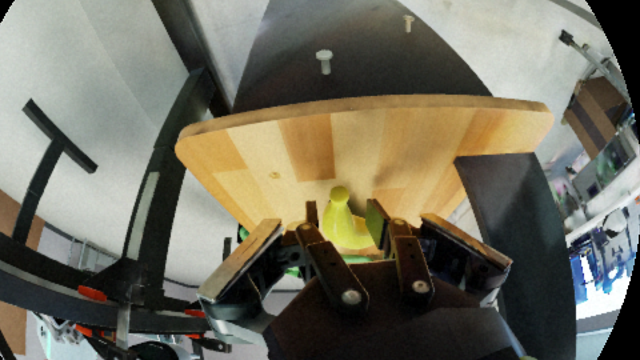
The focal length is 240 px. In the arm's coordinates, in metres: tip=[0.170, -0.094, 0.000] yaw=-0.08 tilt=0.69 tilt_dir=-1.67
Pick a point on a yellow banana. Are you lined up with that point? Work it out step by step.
Yellow banana: at (332, 224)
Where the gripper would land if lowered vertically: (340, 203)
Offset right in the picture ≈ -0.005 m
Offset up in the picture ≈ -0.018 m
Picture right, in the arm's axes = (cos(yaw), sin(yaw)) = (cos(-0.08), sin(-0.08)) = (0.997, -0.080)
Picture up, in the arm's axes = (-sin(yaw), cos(yaw)) = (0.080, 0.997)
Move = offset right * picture right + offset up * picture up = -0.005 * (0.997, -0.080) + (-0.018) * (0.080, 0.997) = (-0.006, -0.018) m
New position = tip + move = (0.170, -0.094) + (-0.006, -0.018) = (0.164, -0.112) m
Length of the move = sqrt((-0.006)^2 + (-0.018)^2) = 0.019 m
Lined up (within 0.02 m)? 0.019 < 0.02, so yes
